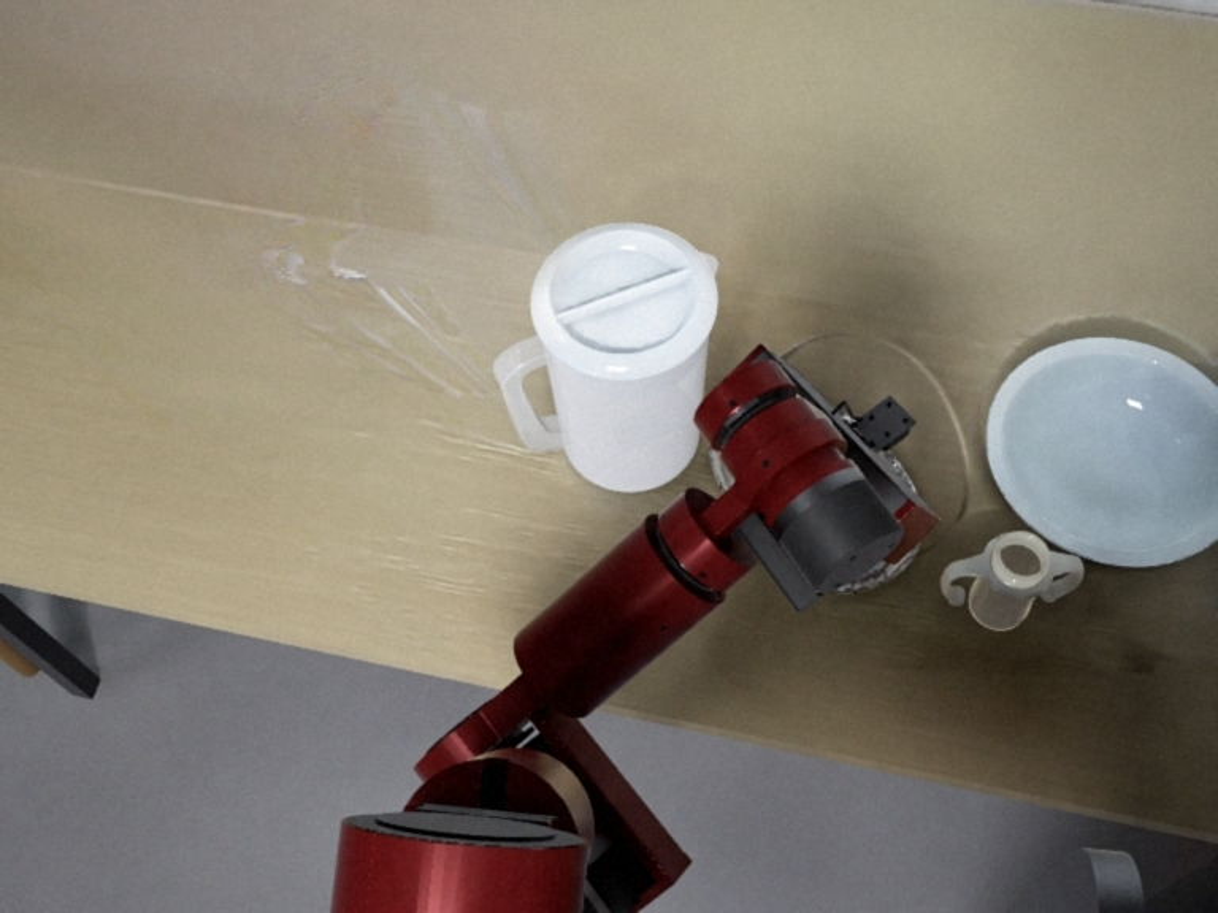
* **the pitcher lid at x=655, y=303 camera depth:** 101.7cm
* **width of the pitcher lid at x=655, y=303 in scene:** 13.4cm
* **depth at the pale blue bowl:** 116.8cm
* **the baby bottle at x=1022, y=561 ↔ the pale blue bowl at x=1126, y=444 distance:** 16.5cm
